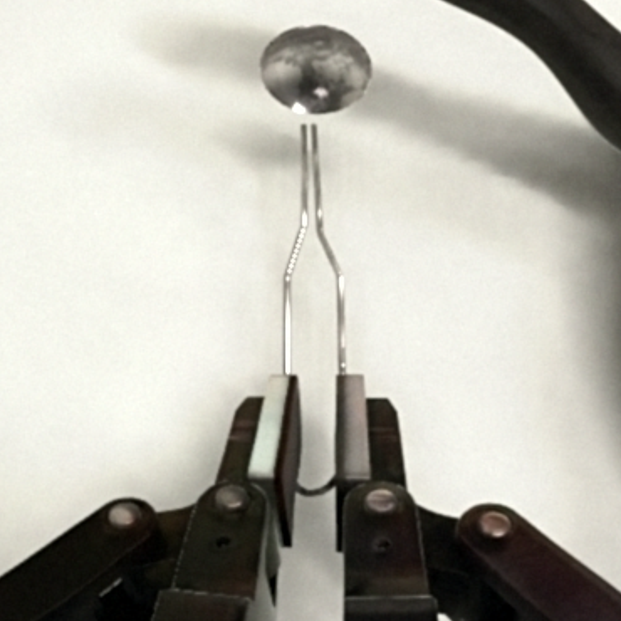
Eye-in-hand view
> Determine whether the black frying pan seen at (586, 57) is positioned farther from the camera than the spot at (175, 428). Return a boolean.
False
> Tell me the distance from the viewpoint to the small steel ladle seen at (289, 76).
16.4 cm.
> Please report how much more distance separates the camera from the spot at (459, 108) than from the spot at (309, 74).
4.6 cm.
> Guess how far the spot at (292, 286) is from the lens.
18.8 cm.
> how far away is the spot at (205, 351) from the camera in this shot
18.2 cm.
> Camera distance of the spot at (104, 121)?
21.9 cm.
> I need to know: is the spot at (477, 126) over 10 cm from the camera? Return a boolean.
True
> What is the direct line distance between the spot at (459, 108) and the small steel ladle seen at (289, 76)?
8.3 cm.
